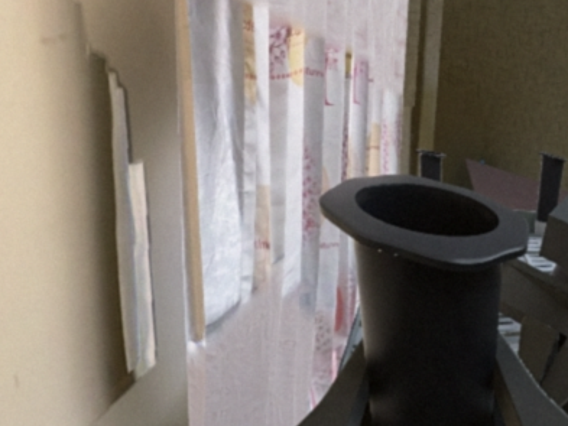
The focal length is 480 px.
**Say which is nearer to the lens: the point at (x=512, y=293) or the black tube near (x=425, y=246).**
the black tube near (x=425, y=246)

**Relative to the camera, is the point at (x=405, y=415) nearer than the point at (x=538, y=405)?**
nope

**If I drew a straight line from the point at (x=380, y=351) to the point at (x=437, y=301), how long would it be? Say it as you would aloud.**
twenty-one millimetres

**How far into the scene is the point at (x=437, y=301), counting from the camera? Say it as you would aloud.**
ninety-five millimetres

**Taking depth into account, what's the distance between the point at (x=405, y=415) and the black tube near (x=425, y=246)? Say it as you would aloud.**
forty-seven millimetres

